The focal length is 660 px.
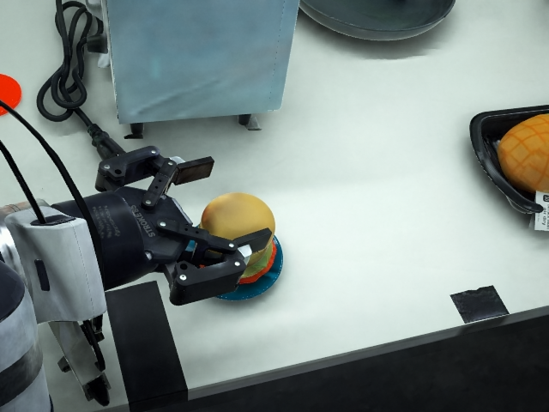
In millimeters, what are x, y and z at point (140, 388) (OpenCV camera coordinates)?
(-114, 155, 563)

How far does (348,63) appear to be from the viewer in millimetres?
855

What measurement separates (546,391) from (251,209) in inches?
44.37

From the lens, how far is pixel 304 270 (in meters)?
0.65

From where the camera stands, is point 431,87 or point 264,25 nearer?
point 264,25

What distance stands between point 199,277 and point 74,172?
0.866ft

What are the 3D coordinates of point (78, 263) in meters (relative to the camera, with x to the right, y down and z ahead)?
(-0.121, 0.036, 0.409)

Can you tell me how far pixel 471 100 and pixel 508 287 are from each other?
0.895 feet

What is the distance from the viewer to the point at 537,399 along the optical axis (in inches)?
56.60

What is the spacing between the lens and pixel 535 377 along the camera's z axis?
4.822ft

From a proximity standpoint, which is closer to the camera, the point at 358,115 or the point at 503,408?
the point at 358,115

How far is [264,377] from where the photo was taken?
596 millimetres

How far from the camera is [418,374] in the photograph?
4.726 ft

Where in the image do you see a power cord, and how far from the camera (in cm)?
(99, 141), 70.2 cm

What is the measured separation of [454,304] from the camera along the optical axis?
2.136 feet

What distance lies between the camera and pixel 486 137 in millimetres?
793

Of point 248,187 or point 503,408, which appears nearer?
point 248,187

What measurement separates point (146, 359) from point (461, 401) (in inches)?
40.19
